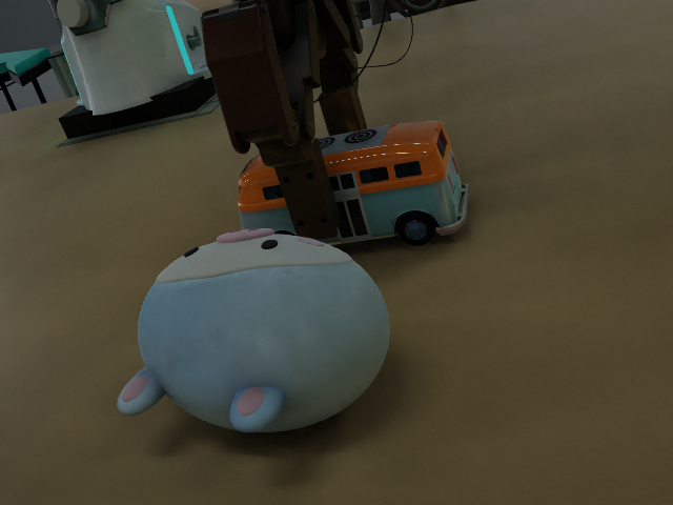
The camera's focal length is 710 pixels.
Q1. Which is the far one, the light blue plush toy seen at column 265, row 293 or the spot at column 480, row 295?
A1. the spot at column 480, row 295

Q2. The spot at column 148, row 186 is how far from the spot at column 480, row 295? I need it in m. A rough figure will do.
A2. 0.36 m

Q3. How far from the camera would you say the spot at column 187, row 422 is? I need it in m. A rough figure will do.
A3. 0.29 m

